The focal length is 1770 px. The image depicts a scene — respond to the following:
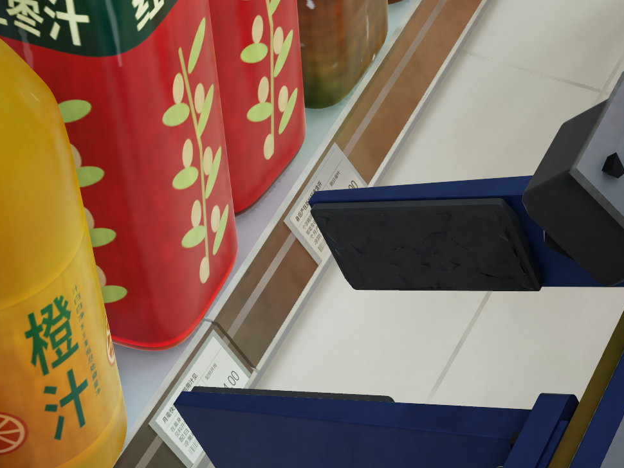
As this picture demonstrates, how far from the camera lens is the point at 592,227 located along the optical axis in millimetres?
303

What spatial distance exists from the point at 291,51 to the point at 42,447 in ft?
0.83

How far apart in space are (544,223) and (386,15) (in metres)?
0.70

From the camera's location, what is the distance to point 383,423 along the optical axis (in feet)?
1.08

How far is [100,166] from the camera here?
0.77 metres

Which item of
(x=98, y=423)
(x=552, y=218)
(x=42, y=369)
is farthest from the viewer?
(x=98, y=423)

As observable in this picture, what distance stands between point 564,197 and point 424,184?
0.09m

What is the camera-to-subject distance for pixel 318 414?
341 millimetres

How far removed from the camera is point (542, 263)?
1.246 feet

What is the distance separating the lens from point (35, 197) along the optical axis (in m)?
0.68

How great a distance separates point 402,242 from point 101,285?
1.516 ft

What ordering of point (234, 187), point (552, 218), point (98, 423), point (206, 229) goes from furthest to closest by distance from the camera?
1. point (234, 187)
2. point (206, 229)
3. point (98, 423)
4. point (552, 218)

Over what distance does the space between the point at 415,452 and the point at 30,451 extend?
461 mm

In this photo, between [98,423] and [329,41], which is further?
[329,41]

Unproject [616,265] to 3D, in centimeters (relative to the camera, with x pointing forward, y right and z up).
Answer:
(30.7, 5.3, -0.6)

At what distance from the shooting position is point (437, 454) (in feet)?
1.07

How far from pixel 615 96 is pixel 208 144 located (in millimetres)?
527

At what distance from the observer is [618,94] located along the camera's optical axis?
0.999ft

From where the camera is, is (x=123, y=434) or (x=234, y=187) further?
(x=234, y=187)

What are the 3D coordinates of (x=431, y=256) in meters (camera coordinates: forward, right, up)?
(0.392, 0.027, -0.005)

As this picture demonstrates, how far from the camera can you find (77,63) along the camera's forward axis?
73.0 centimetres

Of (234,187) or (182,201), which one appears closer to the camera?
(182,201)

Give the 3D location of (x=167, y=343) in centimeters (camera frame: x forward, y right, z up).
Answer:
(86.3, -7.0, -5.3)
